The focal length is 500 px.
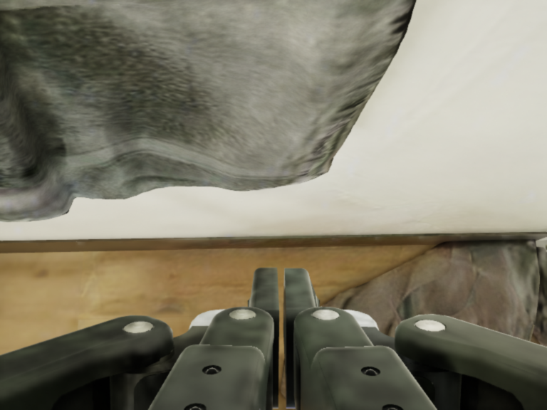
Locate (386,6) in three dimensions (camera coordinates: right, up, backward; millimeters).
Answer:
(57, 100, -252)

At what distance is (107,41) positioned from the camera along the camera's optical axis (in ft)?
0.938

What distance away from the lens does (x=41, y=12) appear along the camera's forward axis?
25.7 cm

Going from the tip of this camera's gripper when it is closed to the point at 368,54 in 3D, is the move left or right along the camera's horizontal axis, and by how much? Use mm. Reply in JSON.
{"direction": "right", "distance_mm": 52}

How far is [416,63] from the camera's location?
484 mm

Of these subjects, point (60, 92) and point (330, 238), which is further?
point (330, 238)

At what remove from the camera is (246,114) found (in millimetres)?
378

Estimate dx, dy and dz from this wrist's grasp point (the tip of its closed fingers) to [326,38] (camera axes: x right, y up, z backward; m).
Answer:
(0.026, 0.116, -0.122)

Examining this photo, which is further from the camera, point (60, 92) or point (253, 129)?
point (253, 129)

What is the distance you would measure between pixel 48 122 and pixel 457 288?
113.5 centimetres

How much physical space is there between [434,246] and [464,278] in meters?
0.110

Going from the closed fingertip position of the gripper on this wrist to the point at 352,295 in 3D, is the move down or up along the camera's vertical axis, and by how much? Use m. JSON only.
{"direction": "down", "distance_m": 0.205}

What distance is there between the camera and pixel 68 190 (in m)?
0.494

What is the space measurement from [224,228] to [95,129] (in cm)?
74.0

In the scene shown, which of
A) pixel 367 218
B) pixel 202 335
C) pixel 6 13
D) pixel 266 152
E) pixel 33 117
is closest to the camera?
pixel 202 335

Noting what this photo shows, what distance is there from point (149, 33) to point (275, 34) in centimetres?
7.0

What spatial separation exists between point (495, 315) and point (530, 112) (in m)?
0.797

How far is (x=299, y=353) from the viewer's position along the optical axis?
8.8cm

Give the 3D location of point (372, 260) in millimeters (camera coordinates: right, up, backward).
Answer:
(264, -148, -1341)

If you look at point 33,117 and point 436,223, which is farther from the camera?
point 436,223

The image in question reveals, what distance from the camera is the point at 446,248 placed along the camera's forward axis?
4.309ft

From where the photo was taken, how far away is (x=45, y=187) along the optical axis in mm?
444

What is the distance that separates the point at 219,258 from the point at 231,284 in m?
0.076

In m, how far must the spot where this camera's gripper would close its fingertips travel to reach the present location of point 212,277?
1.191

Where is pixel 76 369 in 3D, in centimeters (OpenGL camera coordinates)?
(-3.0, -2.5, -7.6)

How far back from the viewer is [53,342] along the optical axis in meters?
0.082

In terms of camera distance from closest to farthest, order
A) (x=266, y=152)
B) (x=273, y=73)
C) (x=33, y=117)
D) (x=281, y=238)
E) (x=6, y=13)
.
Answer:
(x=6, y=13) < (x=273, y=73) < (x=33, y=117) < (x=266, y=152) < (x=281, y=238)
